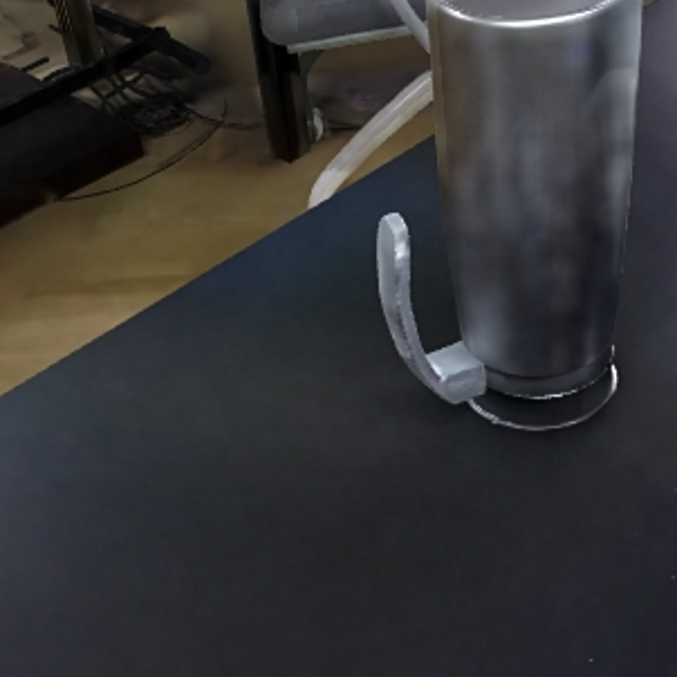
Question: Depth reading at the silver metal container located at (521,5)? (in inches) Round it.
Answer: 21

Question: What's nearer the camera in this picture, the spot at (346,211) or the spot at (545,400)?
Answer: spot at (545,400)

Question: For this image, determine the depth of the spot at (270,415). (in inches) Round it.
Answer: 28

Question: Tell me the distance from the viewpoint to the spot at (467,521). (in inches) Round it.
Answer: 25

Question: Do you think the spot at (413,444) or the spot at (460,610) is closer to the camera?
Answer: spot at (460,610)

Question: What's the distance from my viewpoint to the spot at (122,353)? (in inches) Round it.
Answer: 30

